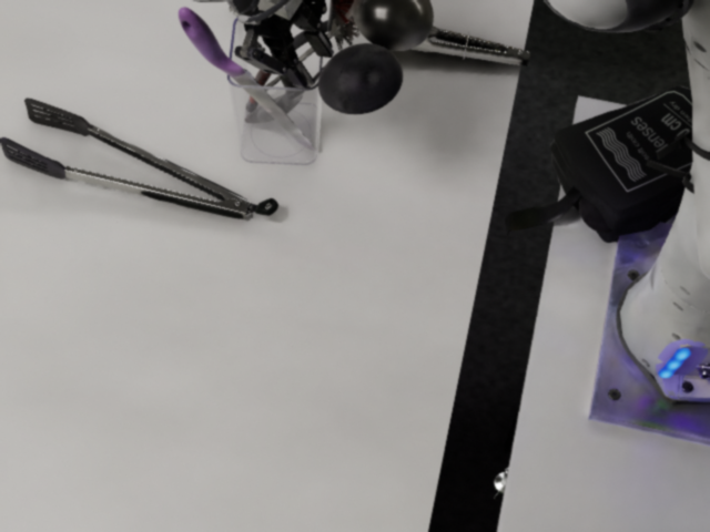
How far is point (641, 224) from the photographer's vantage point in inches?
61.47

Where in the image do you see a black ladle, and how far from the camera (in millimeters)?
[345, 80], 1399 millimeters

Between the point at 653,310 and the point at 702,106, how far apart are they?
37.2 cm

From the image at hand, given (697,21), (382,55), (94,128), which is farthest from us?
(94,128)

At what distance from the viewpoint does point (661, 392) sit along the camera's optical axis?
4.813 feet

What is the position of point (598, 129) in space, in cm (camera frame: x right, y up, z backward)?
(28.6, 16.1, -157.4)

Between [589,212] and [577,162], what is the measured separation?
60 millimetres

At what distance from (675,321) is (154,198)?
2.055 feet

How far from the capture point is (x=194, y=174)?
1.62m

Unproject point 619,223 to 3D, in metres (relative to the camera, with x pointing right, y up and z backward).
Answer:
(0.305, 0.049, -1.544)

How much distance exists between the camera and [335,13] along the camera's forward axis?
149.1 cm

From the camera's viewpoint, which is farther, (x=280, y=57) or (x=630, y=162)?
(x=630, y=162)

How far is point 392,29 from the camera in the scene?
4.697 ft

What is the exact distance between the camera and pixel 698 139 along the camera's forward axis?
1.14m

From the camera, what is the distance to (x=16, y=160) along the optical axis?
5.358 feet

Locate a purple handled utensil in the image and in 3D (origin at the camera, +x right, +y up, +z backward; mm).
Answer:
(210,43), at (-154, 236, -1426)

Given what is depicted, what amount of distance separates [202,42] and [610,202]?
1.619 feet

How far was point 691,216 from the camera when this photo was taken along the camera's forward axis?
1301 mm

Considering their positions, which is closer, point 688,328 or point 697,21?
point 697,21
